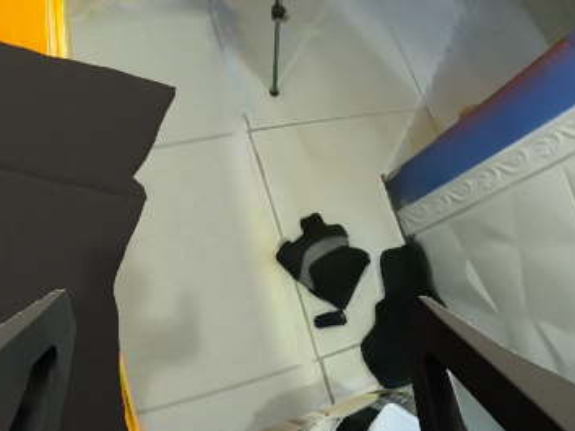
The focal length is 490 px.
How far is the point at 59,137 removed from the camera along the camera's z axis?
275 millimetres

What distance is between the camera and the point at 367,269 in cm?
81.0

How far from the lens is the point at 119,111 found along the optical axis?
0.292m

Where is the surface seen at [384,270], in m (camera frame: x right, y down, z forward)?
(0.163, 0.092, 0.805)

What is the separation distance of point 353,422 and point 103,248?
376 millimetres

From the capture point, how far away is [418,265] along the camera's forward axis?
0.787 meters

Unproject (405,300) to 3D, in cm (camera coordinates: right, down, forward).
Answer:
(19.3, 13.7, 77.0)

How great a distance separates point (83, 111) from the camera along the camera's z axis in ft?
0.934

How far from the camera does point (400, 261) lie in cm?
79.3

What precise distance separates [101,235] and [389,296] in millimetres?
613

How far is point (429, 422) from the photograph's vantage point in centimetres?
10.7

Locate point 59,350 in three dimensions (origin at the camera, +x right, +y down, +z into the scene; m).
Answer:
(-0.055, 0.033, 0.105)

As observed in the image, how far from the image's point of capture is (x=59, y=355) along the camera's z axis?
10.5 cm

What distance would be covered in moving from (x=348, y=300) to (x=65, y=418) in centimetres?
59.8

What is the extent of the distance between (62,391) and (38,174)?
197 mm

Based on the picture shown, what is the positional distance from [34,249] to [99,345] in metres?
0.067

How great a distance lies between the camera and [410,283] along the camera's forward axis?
0.761 metres
